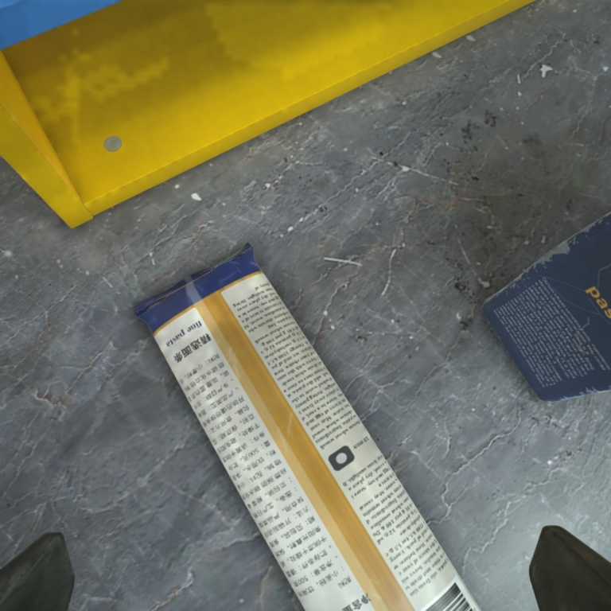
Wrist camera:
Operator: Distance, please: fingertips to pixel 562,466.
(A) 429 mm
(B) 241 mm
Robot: B
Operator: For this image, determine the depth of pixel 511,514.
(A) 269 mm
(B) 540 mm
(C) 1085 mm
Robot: A
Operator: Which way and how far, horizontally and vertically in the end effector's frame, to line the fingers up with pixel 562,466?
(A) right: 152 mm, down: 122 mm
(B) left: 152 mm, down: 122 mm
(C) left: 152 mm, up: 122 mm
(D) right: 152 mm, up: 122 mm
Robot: A
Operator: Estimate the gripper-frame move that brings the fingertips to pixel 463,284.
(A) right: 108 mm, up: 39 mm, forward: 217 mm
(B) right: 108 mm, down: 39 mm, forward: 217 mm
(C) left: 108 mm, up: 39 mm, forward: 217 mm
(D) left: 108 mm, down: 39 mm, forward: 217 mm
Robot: B
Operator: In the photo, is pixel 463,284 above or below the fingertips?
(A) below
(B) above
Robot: B
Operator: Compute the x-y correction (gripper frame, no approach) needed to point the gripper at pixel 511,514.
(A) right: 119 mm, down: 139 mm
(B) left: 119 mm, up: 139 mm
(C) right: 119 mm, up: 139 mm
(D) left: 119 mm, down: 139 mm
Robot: A
